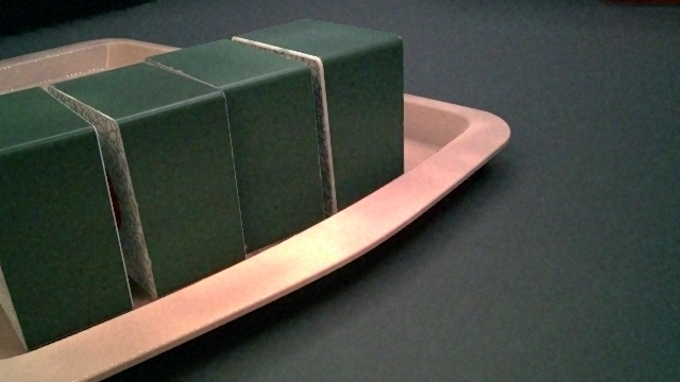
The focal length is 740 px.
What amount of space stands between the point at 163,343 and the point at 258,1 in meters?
0.356

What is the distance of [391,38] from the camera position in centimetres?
16.6

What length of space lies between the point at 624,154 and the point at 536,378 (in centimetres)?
9.8

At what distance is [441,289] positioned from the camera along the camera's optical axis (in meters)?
0.146

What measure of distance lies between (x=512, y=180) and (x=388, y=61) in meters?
0.048

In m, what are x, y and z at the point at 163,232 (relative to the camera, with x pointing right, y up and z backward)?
(-0.034, -0.008, -0.142)

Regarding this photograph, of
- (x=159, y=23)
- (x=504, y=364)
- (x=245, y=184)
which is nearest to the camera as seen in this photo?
(x=504, y=364)

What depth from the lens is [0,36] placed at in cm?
41.7

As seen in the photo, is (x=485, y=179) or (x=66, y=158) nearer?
(x=66, y=158)

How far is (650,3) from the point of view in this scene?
14.06 inches

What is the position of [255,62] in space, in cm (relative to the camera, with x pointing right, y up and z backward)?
(-1.8, 2.7, -15.8)

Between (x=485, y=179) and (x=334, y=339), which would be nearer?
(x=334, y=339)

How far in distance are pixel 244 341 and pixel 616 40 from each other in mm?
228

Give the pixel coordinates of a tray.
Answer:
(97, 351)

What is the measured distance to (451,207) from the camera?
178mm

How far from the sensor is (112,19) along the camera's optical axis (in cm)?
42.9

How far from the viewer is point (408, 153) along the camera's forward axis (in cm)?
20.5

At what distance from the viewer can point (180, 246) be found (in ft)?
0.476
